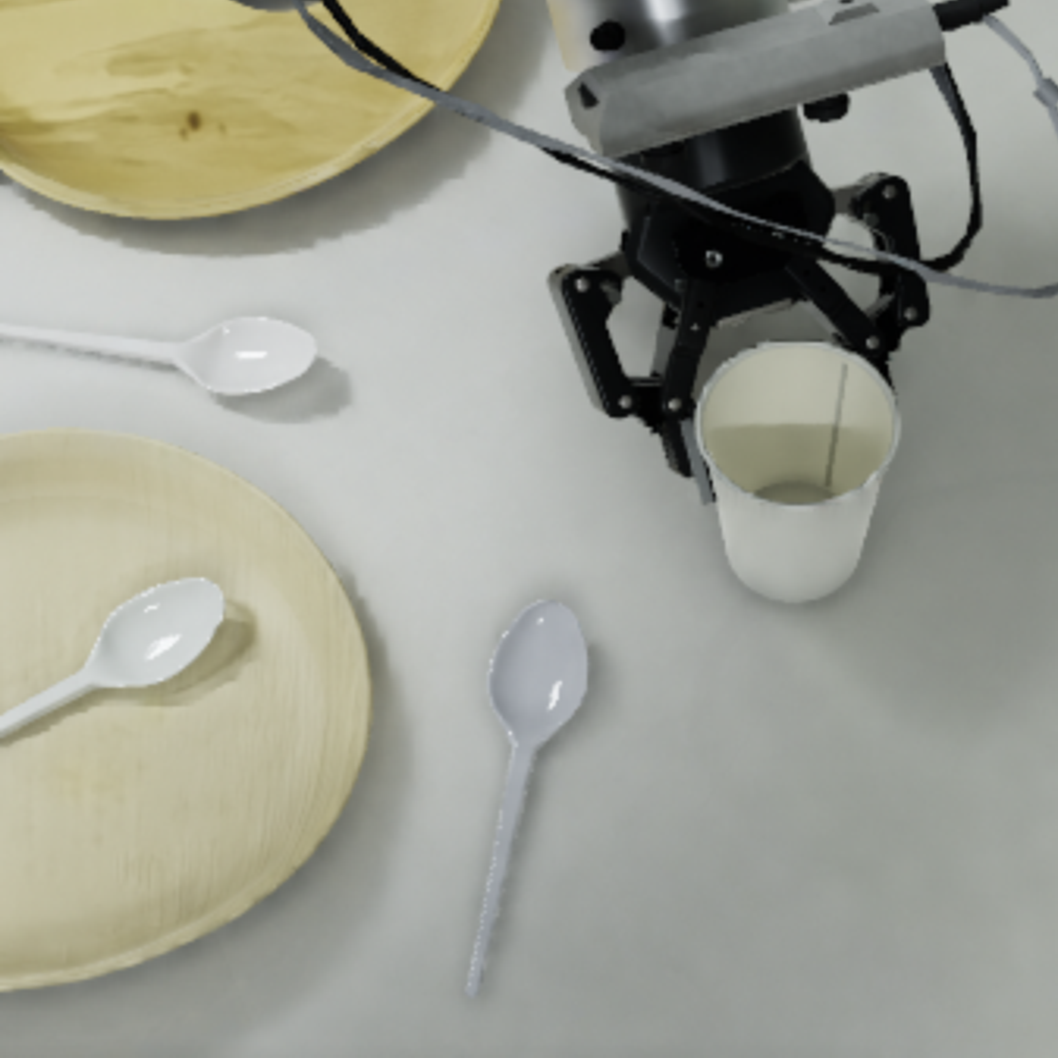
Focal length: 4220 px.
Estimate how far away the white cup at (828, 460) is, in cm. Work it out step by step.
Physical span ≈ 7.1 cm
Endpoints: (716, 490), (897, 442)
Span in the image = √((897 − 716)² + (490 − 442)²) = 187 px
Distance from the camera = focal length × physical span / span in the image = 4220 × 7.1 / 187 = 160.2 cm
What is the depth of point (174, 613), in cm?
161.8
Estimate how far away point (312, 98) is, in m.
1.767
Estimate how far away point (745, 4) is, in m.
1.562
